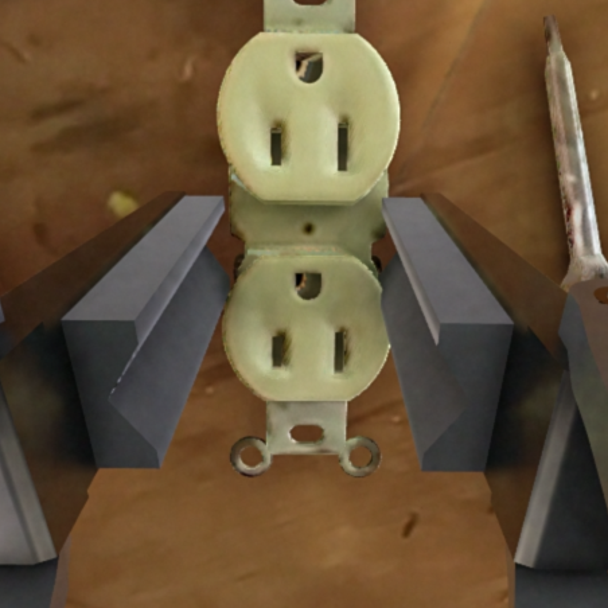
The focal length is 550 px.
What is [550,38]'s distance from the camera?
0.14 m

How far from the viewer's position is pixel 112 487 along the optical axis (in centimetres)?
14.2

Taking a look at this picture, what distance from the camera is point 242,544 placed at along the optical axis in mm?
142

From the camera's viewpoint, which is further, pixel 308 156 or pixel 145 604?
pixel 145 604

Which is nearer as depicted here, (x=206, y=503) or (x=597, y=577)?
(x=597, y=577)

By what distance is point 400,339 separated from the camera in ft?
0.29

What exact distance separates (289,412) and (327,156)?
2.04 inches

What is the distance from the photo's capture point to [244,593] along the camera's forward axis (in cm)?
14.2

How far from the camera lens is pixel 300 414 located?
11.7 centimetres

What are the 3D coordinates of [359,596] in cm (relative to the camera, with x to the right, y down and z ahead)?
(1.5, 8.0, 14.2)

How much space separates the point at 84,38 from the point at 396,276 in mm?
94

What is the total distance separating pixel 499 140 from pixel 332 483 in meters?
0.09

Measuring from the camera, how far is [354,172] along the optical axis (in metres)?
0.11

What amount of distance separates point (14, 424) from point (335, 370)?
7.5 cm

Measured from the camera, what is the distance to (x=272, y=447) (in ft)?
0.39

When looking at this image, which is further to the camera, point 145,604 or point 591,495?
point 145,604

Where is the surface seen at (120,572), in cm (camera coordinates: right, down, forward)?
(-5.0, 7.3, 14.3)
